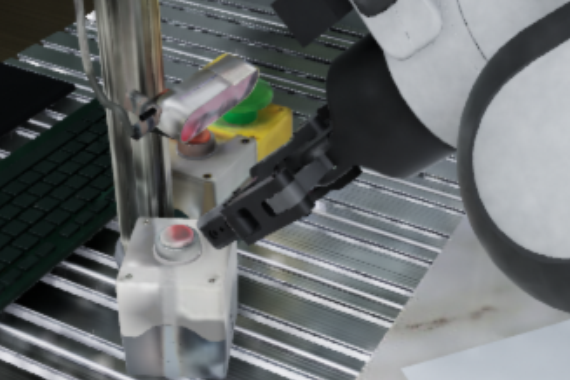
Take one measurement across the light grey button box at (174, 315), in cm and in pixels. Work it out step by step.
Physical size ≈ 10.6 cm
Endpoints: (171, 376), (180, 219)
Size in the image = √((180 - 171)² + (376 - 219)²) = 157 px
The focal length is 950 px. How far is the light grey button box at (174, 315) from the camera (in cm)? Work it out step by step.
Distance = focal length × physical size / size in the image = 950 × 10.6 / 157 = 64.1 cm
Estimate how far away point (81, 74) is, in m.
1.00
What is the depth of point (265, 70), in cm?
102.2
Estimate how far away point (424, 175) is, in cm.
86.9
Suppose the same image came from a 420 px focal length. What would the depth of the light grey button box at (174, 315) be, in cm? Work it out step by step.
Distance = focal length × physical size / size in the image = 420 × 10.6 / 157 = 28.4 cm
